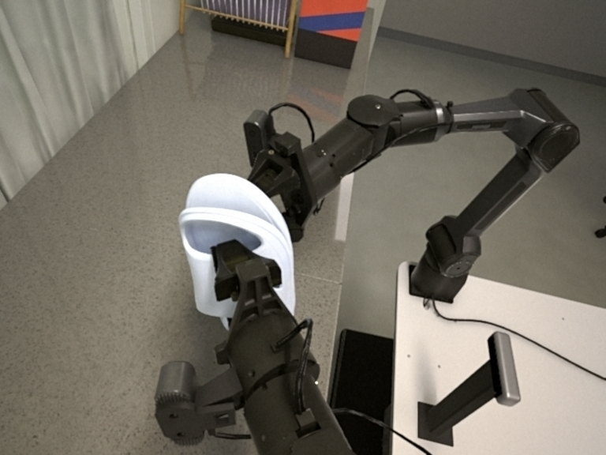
Depth order question: does point (x=80, y=441) come after the purple basket located at (x=266, y=17) going away from the camera?
Options: Yes | No
No
Depth order question: does point (x=535, y=123) come after point (x=84, y=88) going away from the camera?
Options: No | Yes
No
Depth order question: does point (x=323, y=389) come after point (x=91, y=62) going away from the camera?
Options: Yes | No
No
Depth order question: does point (x=167, y=330) come after point (x=132, y=40) going away from the camera?
Options: Yes | No
No
How far off is the purple basket located at (x=266, y=17) from point (x=132, y=40)?
Options: 14.7 inches | 9.6 inches
14.7 inches
